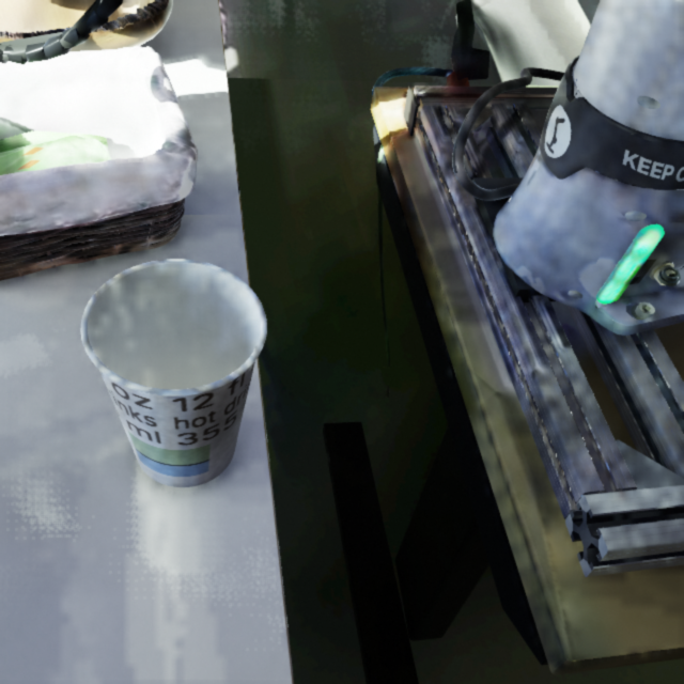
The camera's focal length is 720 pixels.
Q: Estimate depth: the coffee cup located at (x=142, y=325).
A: Around 39.7 cm.
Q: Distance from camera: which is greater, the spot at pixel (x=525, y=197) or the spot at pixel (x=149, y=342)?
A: The spot at pixel (x=525, y=197).
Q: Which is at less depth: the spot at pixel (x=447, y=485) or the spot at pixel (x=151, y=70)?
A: The spot at pixel (x=151, y=70).
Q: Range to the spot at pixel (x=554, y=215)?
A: Around 51.6 cm.
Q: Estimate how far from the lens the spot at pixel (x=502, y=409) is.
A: Around 53.2 cm.
